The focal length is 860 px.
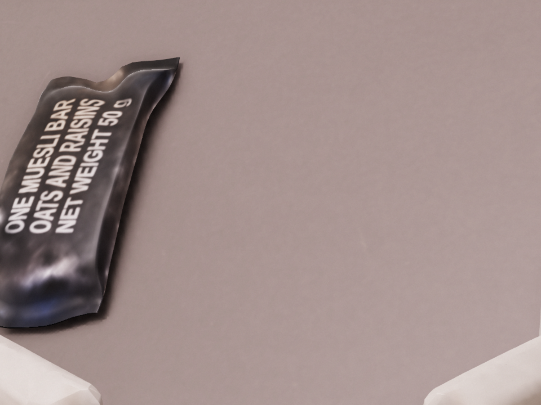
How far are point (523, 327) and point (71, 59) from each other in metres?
0.24

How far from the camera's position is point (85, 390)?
0.10m

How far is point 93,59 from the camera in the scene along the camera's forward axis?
1.249ft

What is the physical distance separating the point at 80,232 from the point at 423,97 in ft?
0.42

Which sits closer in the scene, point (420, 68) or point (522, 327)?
point (522, 327)

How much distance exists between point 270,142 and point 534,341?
207 millimetres

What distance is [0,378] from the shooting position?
0.10m

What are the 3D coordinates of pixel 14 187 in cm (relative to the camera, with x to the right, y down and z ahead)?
(-10.0, -0.6, 33.6)

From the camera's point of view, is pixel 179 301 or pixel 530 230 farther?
pixel 179 301

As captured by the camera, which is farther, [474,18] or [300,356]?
[474,18]

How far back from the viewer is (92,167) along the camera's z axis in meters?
0.32

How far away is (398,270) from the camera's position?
265mm

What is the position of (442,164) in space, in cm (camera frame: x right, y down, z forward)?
(5.6, -1.2, 27.9)

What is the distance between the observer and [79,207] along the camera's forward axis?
31.2 centimetres

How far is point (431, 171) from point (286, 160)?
5.4cm

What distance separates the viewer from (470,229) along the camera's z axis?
263mm

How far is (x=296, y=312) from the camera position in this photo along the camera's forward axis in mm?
272
